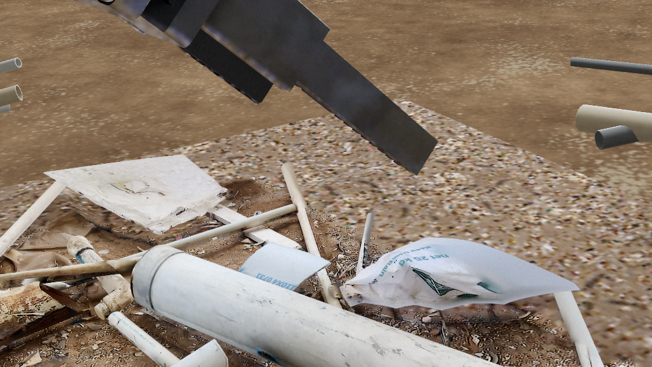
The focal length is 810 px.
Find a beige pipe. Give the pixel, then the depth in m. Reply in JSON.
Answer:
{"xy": [297, 199], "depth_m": 1.824}

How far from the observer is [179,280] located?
4.419ft

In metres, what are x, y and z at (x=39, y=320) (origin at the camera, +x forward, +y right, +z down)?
(1.371, -0.486, 0.232)

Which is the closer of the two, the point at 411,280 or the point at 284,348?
the point at 284,348

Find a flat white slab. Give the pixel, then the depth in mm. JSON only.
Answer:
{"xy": [119, 186], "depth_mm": 1870}

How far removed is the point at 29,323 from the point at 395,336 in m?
0.635

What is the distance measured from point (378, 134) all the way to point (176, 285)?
3.807 ft

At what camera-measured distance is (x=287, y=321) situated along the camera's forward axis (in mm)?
1217

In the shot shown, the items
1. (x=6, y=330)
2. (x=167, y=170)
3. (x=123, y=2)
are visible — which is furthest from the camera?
(x=167, y=170)

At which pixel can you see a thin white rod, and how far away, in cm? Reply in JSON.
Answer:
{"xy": [359, 267], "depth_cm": 153.4}

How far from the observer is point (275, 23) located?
7.89 inches

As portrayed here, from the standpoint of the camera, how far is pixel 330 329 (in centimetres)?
118.1

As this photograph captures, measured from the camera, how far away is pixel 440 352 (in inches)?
43.56

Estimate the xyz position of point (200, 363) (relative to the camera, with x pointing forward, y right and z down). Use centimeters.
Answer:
(113.5, -17.6, 25.3)

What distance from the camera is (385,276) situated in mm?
1383

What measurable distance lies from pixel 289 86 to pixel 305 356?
102.0 centimetres

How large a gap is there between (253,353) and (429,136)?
108.3 cm

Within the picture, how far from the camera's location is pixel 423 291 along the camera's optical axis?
135.1cm

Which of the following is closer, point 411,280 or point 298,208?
point 411,280

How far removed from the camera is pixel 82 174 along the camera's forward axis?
1932 millimetres
